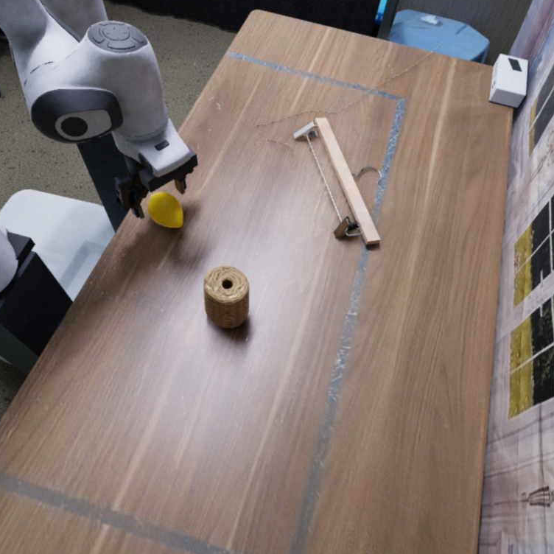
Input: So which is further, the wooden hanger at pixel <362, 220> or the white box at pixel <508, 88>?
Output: the white box
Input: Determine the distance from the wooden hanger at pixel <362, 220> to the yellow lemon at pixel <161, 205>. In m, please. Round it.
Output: 0.39m
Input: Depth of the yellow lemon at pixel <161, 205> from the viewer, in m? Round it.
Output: 0.85m
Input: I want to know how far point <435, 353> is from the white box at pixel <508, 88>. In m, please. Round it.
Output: 0.71m
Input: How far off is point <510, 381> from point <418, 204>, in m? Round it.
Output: 0.40m
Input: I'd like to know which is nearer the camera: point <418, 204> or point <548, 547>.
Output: point <548, 547>
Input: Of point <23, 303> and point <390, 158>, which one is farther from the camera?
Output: point <390, 158>
